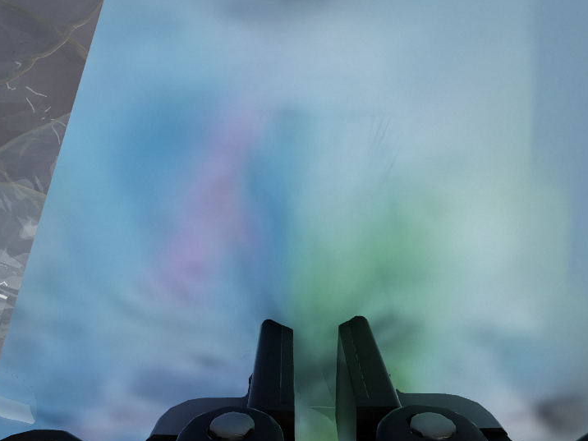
Q: depth check: the spot at pixel <521, 193> vs the spot at pixel <283, 365>, which is farther
A: the spot at pixel <521, 193>
Q: At what distance from the camera does the spot at pixel <481, 282> appear?
A: 107mm
Q: Can you tell how far the spot at pixel <370, 240> is from the camera?
A: 93mm
Q: From the camera, how far is the spot at pixel <51, 244>?
A: 98mm
Q: Please estimate how far the spot at pixel <262, 163> lies from the spot at pixel <475, 319>.
A: 61mm
Q: Out of the spot at pixel <475, 319> and the spot at pixel <262, 163>, which is closer in?
A: the spot at pixel <262, 163>
Q: What is the direct line distance between the spot at pixel <51, 244> and the spot at pixel <370, 240>?
A: 62mm
Q: Q: distance between the spot at pixel <521, 193> and the spot at pixel <481, 282>?
A: 21mm
